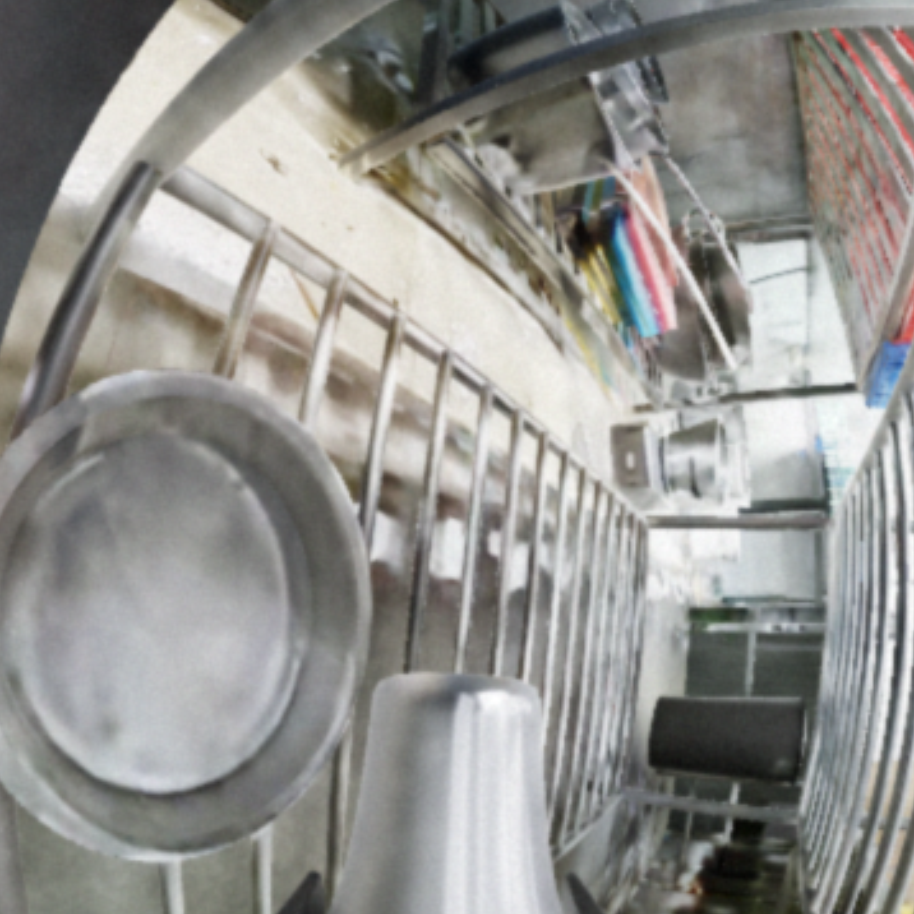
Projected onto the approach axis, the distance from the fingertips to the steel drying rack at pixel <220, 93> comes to 7 centimetres.
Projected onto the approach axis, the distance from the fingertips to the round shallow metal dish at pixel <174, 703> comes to 15 centimetres.
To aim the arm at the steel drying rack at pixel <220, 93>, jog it 12 centimetres to the left and 31 centimetres up.
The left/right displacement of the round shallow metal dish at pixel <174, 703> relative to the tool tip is 16 centimetres to the left.
